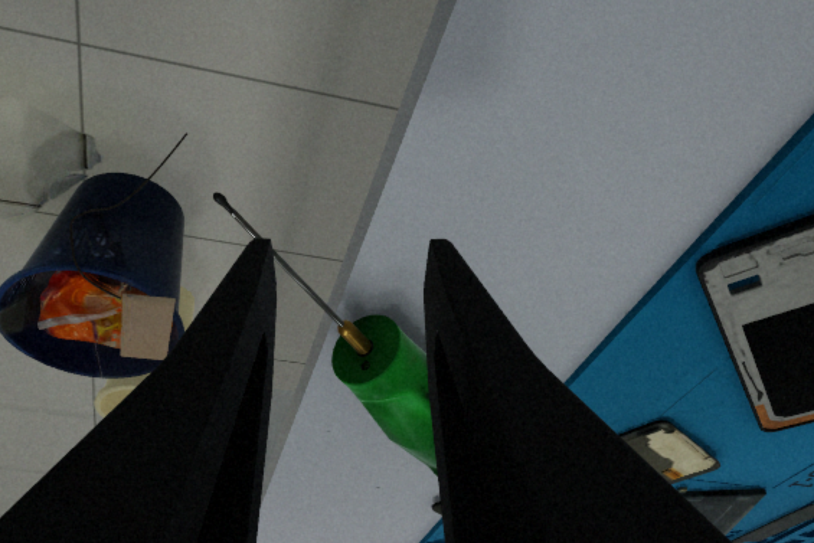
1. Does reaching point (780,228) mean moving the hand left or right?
Right.
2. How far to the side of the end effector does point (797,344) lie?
19.3 centimetres right.
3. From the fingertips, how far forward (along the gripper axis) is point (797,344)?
8.6 centimetres.
